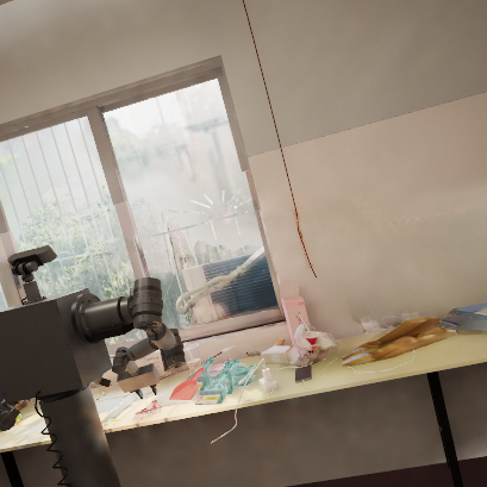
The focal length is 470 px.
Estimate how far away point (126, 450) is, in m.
2.65
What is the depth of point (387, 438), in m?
2.44
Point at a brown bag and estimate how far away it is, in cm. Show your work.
Location: (399, 337)
Opposite edges: (342, 359), (441, 324)
Apparent span = sqrt((441 - 342)^2 + (359 - 324)^2) = 105 px
Actual span: about 46.9 cm
Distance from the camera = focal length * actual span / apparent span = 470 * 46.9 / 105 = 209.9 cm
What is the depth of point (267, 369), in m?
1.96
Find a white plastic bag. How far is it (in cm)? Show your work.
Location: (310, 341)
Opposite edges: (296, 365), (317, 332)
Apparent span = sqrt((317 - 296)^2 + (365 - 332)^2) = 39 px
Actual span: about 17.7 cm
Distance from the camera = focal length * actual span / apparent span = 470 * 17.7 / 39 = 213.3 cm
